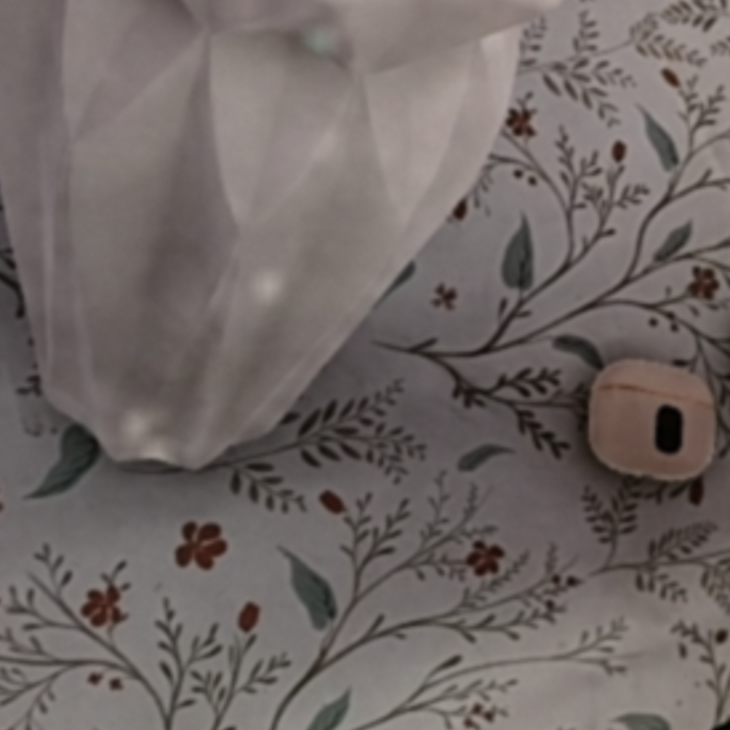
Operator: What's the front-to-back distance from point (318, 67) to point (728, 398), relative to the camera, in meters?
Robot: 0.269
Operator: How far does the camera sit from point (134, 518), in meters?
Robot: 0.294
Operator: Say the depth of the pale pink earbud case seen at (635, 398). Report lengths in meters.
Robot: 0.334
Operator: Which one is more in the foreground, point (201, 446) or point (664, 435)?
Robot: point (201, 446)
Operator: Tell me the distance from the viewpoint to point (424, 699). Report lengths in meters.
Robot: 0.304
Operator: how about point (395, 366), is it farther than 0.2 m from the camera
Robot: Yes.
